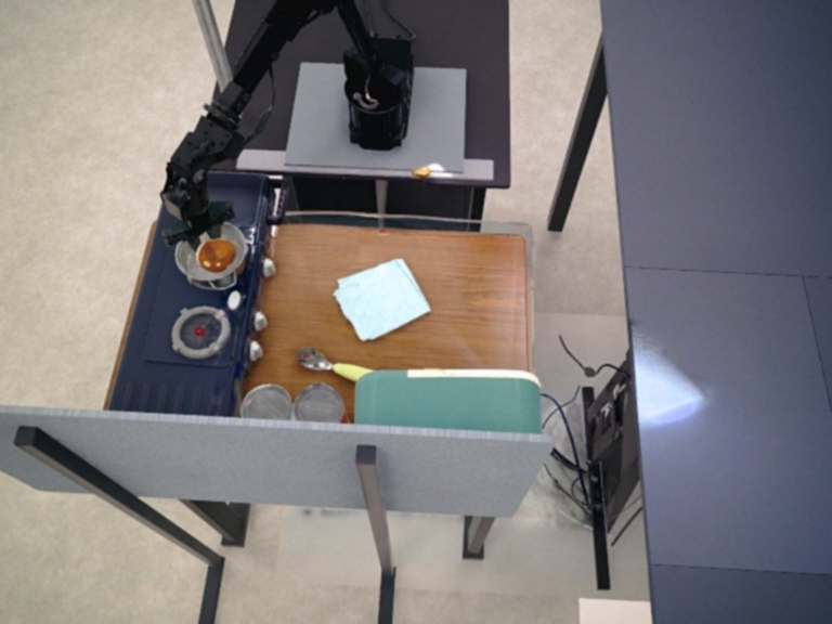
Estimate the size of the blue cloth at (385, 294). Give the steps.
Actual size ≈ 11.9 cm
Opposite edges: (345, 315), (414, 280)
Size in pixels = √((414 − 345)² + (315 − 280)²) = 77 px
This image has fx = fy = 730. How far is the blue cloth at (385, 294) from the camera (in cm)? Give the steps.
Depth = focal length × actual size ÷ size in pixels = 730 × 11.9 ÷ 77 = 112.8 cm
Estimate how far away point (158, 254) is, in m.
1.094
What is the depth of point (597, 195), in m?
2.037
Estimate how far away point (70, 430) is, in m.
0.806
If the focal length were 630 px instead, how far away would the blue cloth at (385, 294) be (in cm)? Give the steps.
Depth = focal length × actual size ÷ size in pixels = 630 × 11.9 ÷ 77 = 97.4 cm
